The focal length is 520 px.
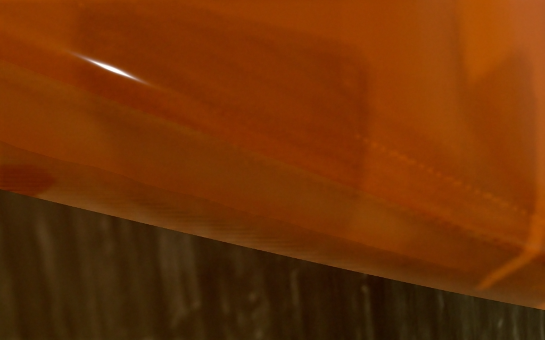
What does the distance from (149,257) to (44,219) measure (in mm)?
48

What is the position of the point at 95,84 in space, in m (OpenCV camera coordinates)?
(-0.014, -0.007, 0.042)

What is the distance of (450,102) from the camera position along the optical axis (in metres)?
0.069

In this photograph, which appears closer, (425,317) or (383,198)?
(383,198)

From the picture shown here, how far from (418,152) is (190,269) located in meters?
0.191

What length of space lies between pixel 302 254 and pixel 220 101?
0.127 ft

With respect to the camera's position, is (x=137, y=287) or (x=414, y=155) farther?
(x=137, y=287)

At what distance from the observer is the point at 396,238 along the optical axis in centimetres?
7.8

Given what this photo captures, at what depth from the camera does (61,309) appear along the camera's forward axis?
0.677 feet

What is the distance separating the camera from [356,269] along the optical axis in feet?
0.291

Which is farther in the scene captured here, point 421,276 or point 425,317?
point 425,317

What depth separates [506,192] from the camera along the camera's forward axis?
0.259ft

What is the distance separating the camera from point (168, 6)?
0.043m

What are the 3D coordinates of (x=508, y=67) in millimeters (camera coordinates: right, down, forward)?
(35, -15, 78)

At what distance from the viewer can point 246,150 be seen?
0.170 ft

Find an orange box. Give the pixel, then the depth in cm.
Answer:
(274, 239), 7.4 cm

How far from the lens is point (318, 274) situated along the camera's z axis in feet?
0.954

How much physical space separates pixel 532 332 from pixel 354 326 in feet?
0.746
